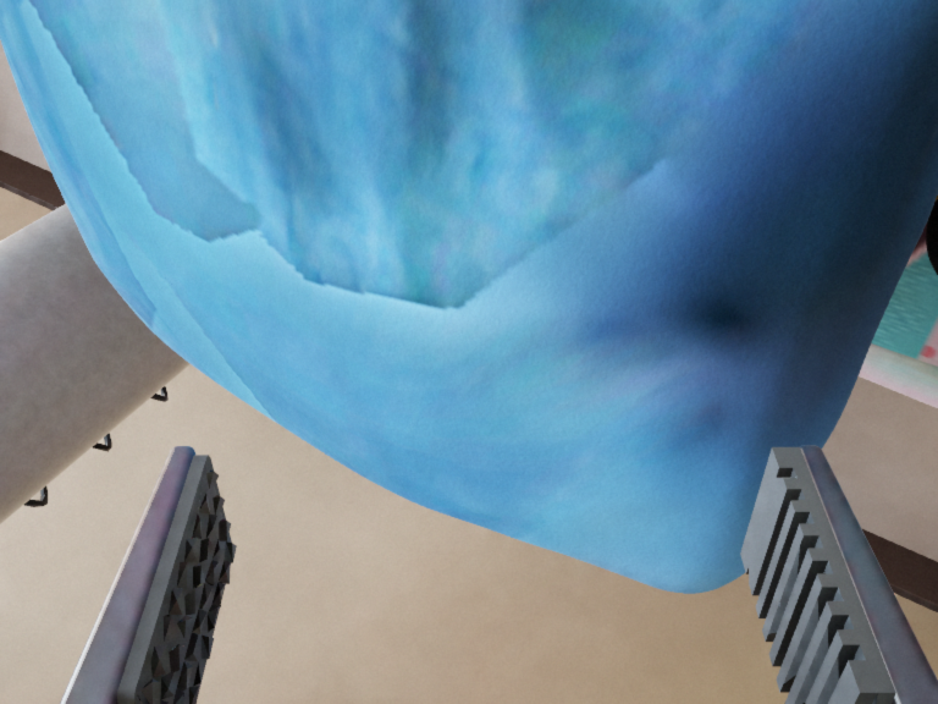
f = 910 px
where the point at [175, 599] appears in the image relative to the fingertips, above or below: below
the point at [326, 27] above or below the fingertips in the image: above
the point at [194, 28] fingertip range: 6.0 inches
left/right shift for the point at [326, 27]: left by 1.4 inches
